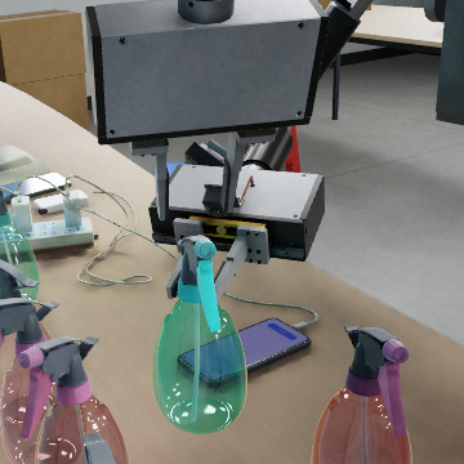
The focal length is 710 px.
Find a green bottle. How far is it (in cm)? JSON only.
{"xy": [206, 401], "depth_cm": 61.3}
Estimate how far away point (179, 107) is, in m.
0.484
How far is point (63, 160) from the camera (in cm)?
163.5
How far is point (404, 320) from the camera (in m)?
0.936
